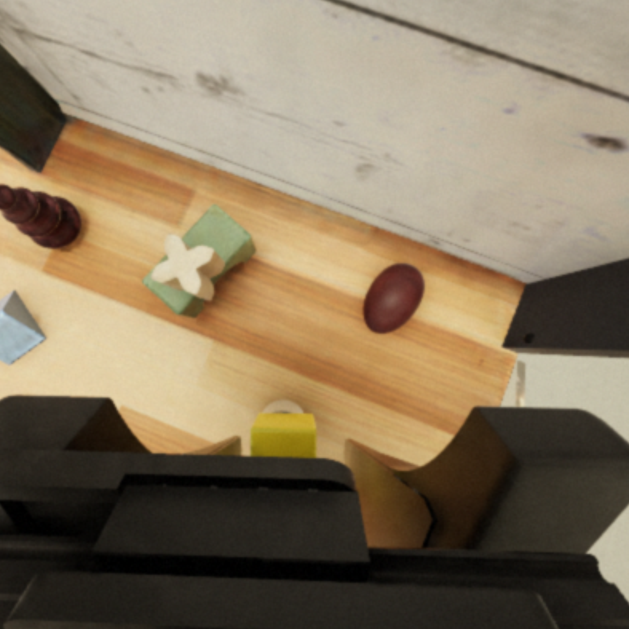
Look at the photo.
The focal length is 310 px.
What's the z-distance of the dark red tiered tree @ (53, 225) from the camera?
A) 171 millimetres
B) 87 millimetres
A)
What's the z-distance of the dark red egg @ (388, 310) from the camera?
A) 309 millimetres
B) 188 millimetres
B)
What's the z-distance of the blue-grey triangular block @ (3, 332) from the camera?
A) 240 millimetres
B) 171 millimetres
B)
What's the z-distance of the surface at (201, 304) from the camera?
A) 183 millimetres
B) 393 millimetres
A)
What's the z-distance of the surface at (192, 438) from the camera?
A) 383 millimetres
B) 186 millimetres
B)
